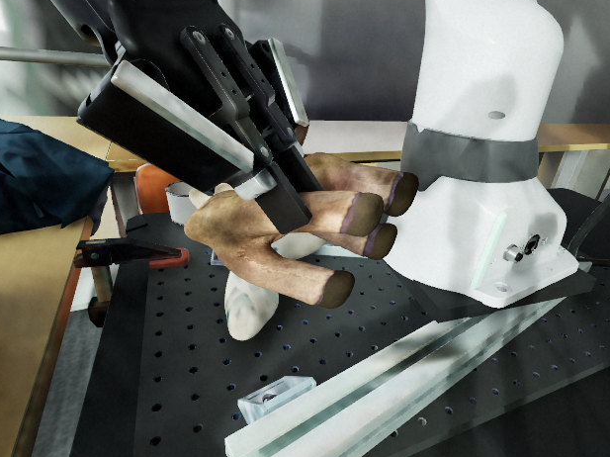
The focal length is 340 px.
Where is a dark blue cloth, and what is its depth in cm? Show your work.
Pixel: (9, 162)
Endpoints: (37, 228), (38, 130)
Size in the image = √((38 − 37)² + (228 − 130)²) = 98 px
Actual size ≈ 13.8 cm
Distance from the camera = focal length × actual size ÷ size in the image = 340 × 13.8 ÷ 98 = 47.9 cm
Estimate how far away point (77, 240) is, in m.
0.468
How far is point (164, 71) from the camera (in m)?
0.143
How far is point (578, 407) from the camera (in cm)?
29.9
